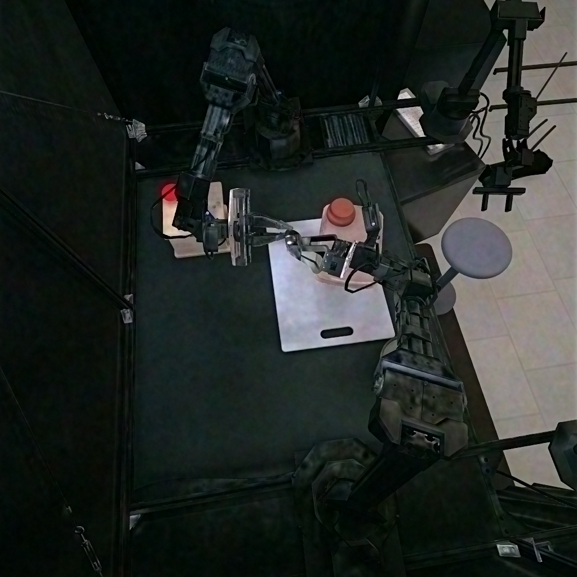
The camera is separated from point <182, 45> by 94.2 centimetres.
Relative to the camera, point <311, 442> sits at a depth of 80.1 centimetres.
Point <121, 402> appears at a camera distance of 83.3 centimetres.
The real-world distance between point <94, 478> and point <311, 442> is approximately 42.3 centimetres.
The direct distance between point <29, 111> and point <575, 442> works out to 120.3 centimetres.
The nearer to the camera, of point <402, 177> and point <29, 111>, is point <29, 111>.
The straight-line distance between point <182, 45> and point <121, 402> is 89.4 centimetres.
Point <94, 478> is at a depth of 66.6 centimetres.
